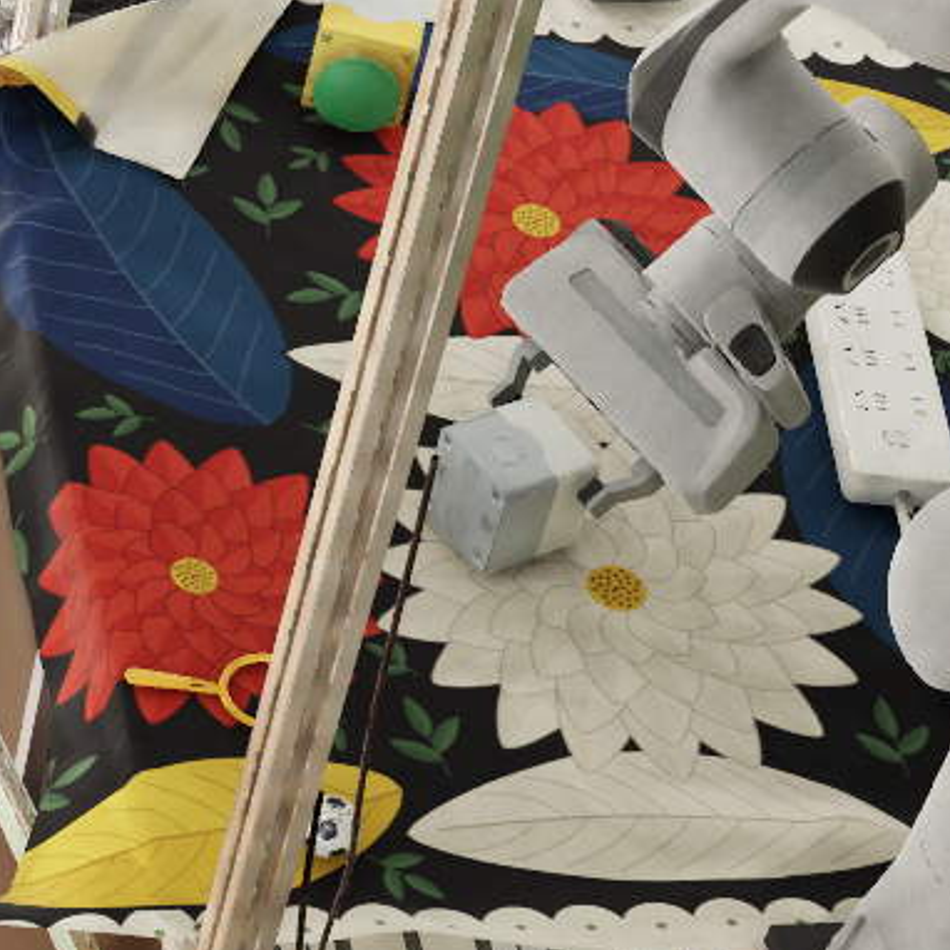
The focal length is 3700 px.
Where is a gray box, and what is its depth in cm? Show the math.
Location: (501, 456)
Edges: (486, 413), (538, 554)
Size in the image = √((538 − 486)² + (554 − 413)²) = 150 px
Real size ≈ 9.3 cm
Distance = focal length × real size ÷ size in the image = 3700 × 9.3 ÷ 150 = 229.4 cm
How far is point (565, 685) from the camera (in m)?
2.198
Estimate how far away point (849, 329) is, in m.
2.441
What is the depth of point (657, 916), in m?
2.063
